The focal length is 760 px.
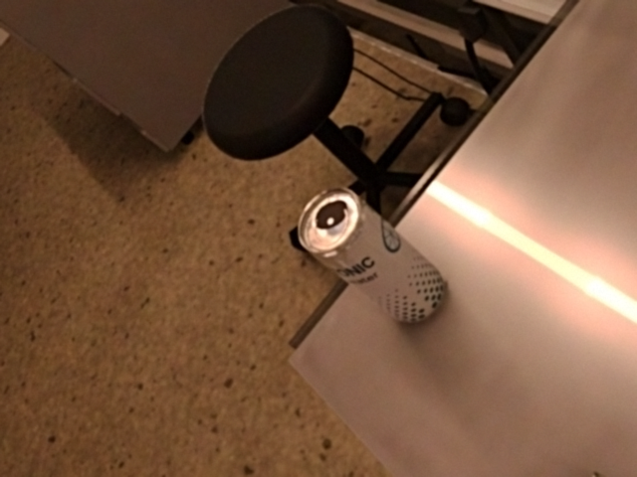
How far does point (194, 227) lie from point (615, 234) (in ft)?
5.752

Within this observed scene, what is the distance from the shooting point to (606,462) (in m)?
0.479

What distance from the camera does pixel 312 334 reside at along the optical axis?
66.6 cm

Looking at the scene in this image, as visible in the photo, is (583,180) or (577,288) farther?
(583,180)

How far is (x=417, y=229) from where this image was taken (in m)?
0.653

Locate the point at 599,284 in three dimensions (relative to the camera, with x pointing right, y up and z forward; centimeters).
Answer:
(19.8, -3.3, 53.6)

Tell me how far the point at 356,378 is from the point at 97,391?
1.661 meters

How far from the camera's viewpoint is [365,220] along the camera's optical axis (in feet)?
1.698

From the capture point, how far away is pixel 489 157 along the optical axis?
64.4cm

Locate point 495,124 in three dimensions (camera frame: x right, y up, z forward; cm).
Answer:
(15.2, 9.8, 65.6)

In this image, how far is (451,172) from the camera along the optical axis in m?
0.660

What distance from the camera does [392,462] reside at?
0.565 m

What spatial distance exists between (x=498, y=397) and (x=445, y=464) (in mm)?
61

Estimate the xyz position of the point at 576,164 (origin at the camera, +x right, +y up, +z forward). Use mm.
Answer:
(201, 58, 591)

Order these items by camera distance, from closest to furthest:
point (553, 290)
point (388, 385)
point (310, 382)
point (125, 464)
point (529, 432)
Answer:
point (529, 432)
point (553, 290)
point (388, 385)
point (310, 382)
point (125, 464)

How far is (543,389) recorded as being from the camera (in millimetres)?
524

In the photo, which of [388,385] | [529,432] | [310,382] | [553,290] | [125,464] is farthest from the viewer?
[125,464]

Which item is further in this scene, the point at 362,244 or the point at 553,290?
the point at 553,290

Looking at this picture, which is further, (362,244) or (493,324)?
(493,324)

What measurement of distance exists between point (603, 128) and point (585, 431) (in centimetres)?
23.8

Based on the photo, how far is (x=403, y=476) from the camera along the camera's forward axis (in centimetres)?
55.5

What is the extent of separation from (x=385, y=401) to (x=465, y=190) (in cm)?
19.0

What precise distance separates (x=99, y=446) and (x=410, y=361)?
1.618 metres
